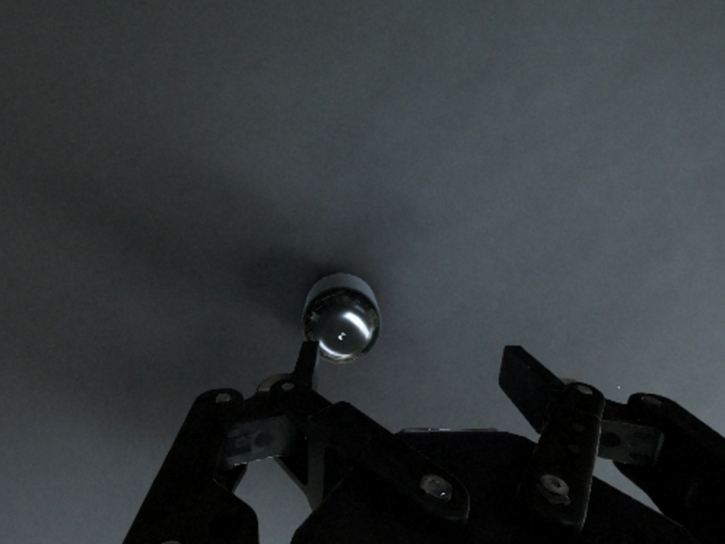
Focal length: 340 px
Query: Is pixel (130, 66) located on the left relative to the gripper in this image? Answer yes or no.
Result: Yes
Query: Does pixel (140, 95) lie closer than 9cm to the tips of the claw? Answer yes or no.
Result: No
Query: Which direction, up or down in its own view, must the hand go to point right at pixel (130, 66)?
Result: up
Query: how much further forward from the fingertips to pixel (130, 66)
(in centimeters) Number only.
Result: 8.4
